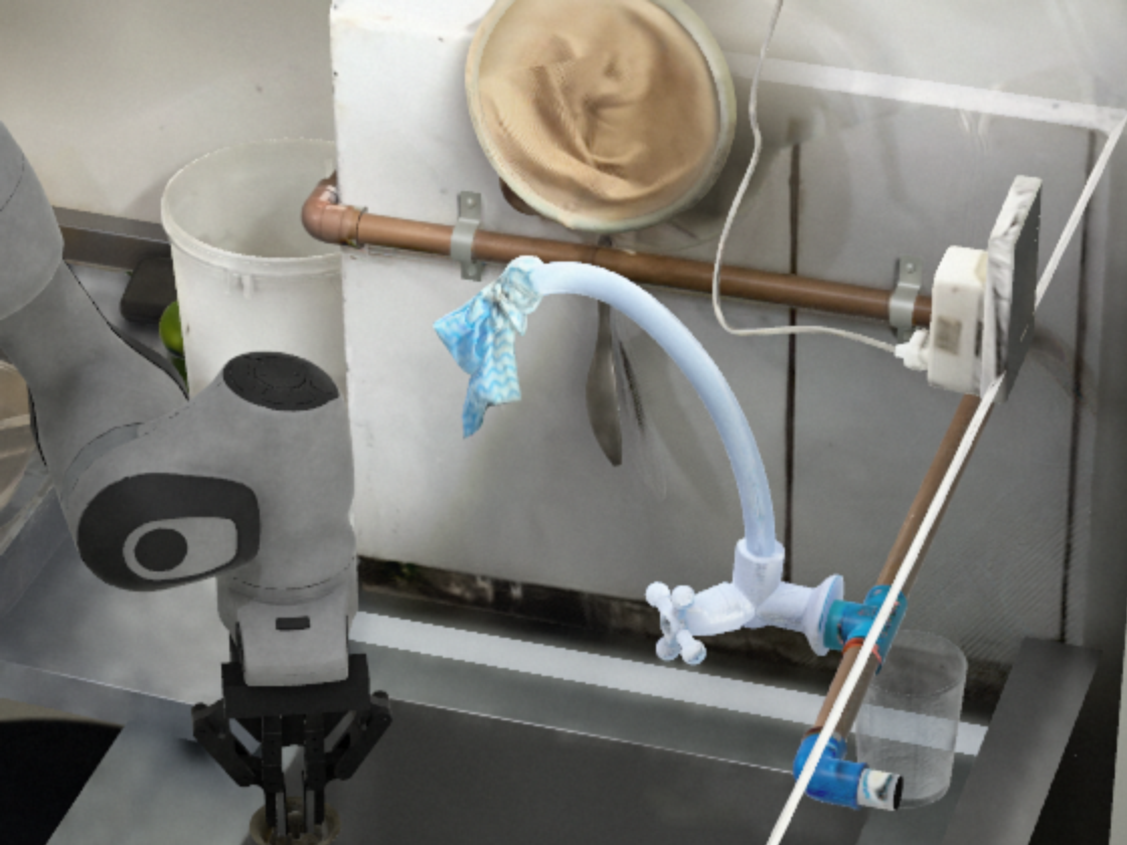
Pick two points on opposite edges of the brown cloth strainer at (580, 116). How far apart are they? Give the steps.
Real size ≈ 17.8 cm
Edges: (470, 116), (736, 116)
Size in pixels = 736 − 470 = 266 px
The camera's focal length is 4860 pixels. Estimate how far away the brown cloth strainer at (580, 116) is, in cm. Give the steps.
Depth = focal length × real size ÷ size in pixels = 4860 × 17.8 ÷ 266 = 325.2 cm
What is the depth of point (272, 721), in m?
3.080
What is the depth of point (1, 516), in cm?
348.2
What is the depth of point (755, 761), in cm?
330.6
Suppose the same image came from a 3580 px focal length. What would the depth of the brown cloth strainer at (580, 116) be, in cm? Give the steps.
Depth = focal length × real size ÷ size in pixels = 3580 × 17.8 ÷ 266 = 239.6 cm
